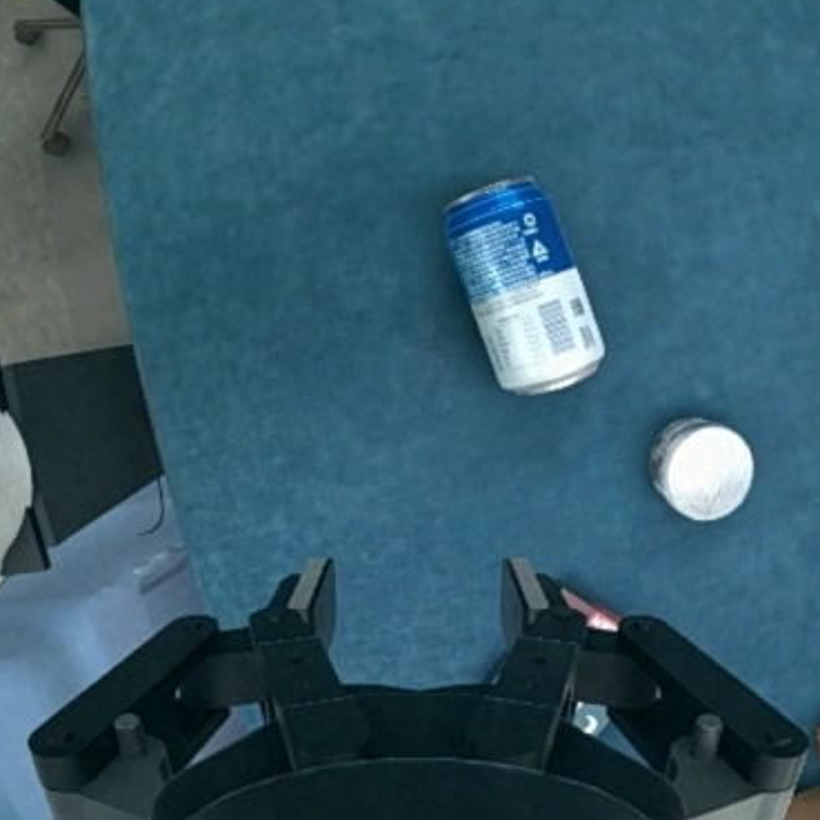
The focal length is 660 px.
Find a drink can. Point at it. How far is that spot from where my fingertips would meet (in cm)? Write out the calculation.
Where the fingertips would meet: pixel (418, 594), depth ≈ 18.9 cm
Drink can: pixel (510, 296), depth ≈ 33.7 cm
Ahead = object depth − fingertip depth = 33.7 − 18.9 = 14.8 cm
Right of the fingertips ≈ 4.8 cm
Down from the fingertips ≈ -12.6 cm
Total distance = √(ahead² + right² + down²) = √(14.8² + 4.8² + (-12.6)²) = 20.0 cm
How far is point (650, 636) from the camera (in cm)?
13.6
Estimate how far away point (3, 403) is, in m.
0.415
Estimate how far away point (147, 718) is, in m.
0.113
